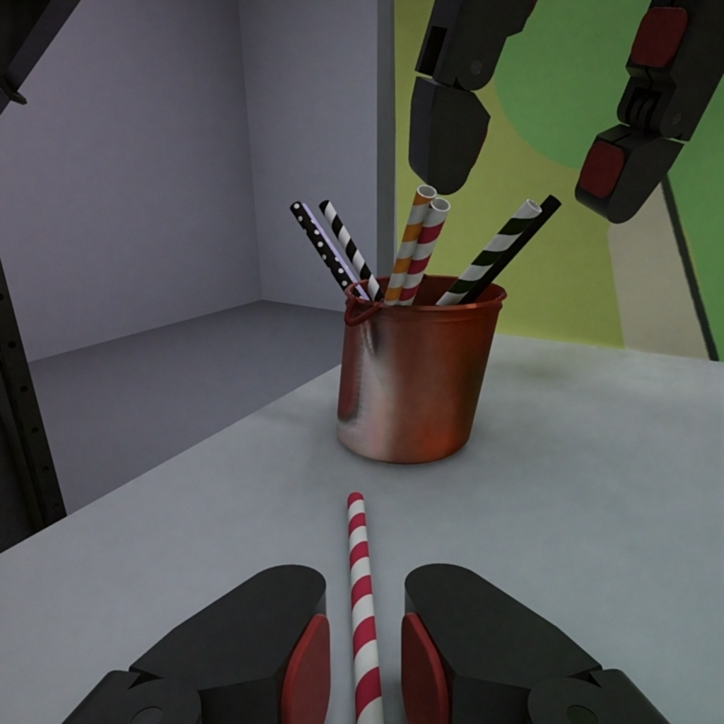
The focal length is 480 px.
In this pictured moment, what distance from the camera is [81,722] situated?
9.8 cm

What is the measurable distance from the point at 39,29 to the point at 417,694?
0.344 meters

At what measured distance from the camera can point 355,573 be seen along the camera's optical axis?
0.207 meters

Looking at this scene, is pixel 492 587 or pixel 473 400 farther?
pixel 473 400

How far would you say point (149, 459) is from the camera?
1.706 metres

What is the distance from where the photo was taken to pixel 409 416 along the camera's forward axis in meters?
0.286

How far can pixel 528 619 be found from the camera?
13.0cm

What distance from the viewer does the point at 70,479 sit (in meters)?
1.593

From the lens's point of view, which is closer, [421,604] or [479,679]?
[479,679]

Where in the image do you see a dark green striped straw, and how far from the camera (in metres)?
(503,237), 0.237 metres

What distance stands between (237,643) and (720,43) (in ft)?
1.181

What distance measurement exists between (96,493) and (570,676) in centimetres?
170.5

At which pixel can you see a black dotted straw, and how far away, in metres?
(308, 225), 0.327 metres

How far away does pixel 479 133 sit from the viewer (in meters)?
0.262

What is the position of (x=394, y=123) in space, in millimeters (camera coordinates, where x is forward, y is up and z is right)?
(691, 345, 48)

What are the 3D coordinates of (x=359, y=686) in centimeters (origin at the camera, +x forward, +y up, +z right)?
(16.1, -10.9, -0.1)

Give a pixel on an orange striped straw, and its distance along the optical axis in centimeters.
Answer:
[396, 278], 25.0 centimeters

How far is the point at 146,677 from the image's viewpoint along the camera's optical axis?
4.46 inches

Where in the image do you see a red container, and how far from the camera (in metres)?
(423,378), 0.277 metres

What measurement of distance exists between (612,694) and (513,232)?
18.9 centimetres

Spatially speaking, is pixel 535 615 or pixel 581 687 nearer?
pixel 581 687
